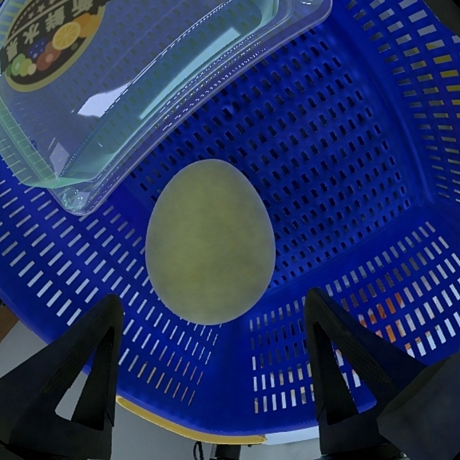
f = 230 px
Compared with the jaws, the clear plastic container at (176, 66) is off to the left.
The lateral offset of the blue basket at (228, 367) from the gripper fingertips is 0.014 m to the right.
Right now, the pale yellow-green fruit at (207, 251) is 0.026 m from the gripper tips.
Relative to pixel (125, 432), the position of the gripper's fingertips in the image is higher.
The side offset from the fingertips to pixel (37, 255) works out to 0.095 m to the left.
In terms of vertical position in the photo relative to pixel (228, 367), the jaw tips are further up.
